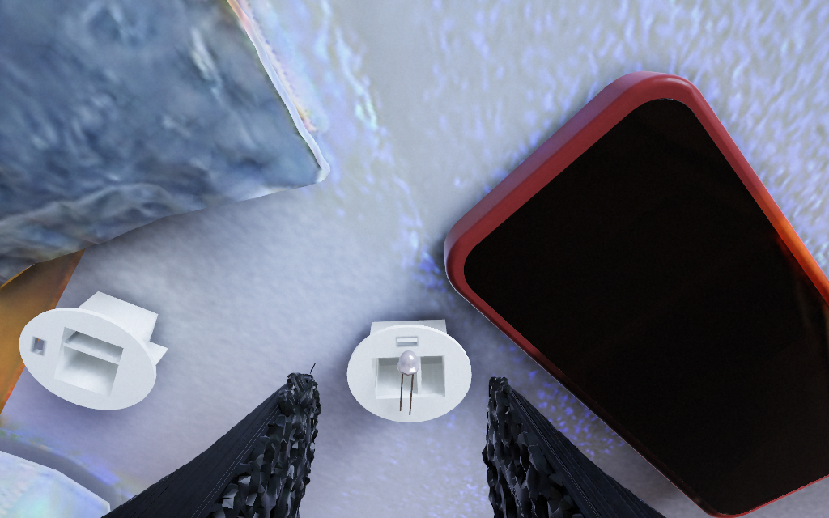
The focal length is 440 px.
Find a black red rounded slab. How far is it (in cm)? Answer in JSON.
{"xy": [658, 188], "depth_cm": 9.1}
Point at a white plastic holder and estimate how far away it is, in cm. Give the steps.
Position in the image: (120, 363)
Edge pixels: (71, 402), (111, 296)
Span in the image = √((111 - 71)² + (402 - 296)²) = 113 px
Actual span ≈ 3.0 cm
Distance = focal length × actual span / span in the image = 440 × 3.0 / 113 = 11.7 cm
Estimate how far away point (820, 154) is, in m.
0.10
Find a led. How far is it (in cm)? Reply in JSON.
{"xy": [409, 365], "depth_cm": 10.5}
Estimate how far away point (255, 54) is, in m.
0.08
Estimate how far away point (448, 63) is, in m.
0.10
